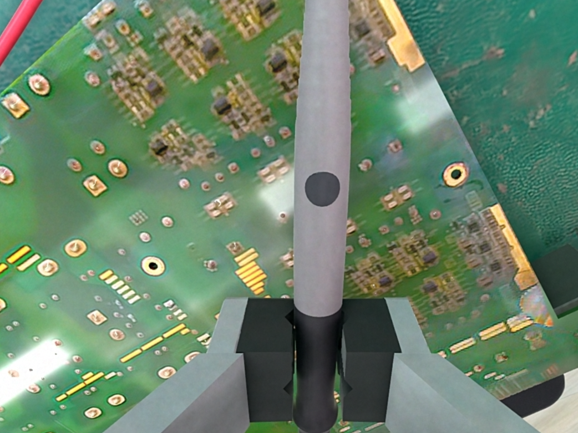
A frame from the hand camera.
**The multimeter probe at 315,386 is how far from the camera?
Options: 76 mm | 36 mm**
76 mm

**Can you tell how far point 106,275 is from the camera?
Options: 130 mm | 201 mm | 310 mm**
130 mm

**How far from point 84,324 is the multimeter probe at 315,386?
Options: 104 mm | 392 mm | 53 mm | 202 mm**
104 mm

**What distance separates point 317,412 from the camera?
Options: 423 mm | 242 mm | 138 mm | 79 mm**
79 mm

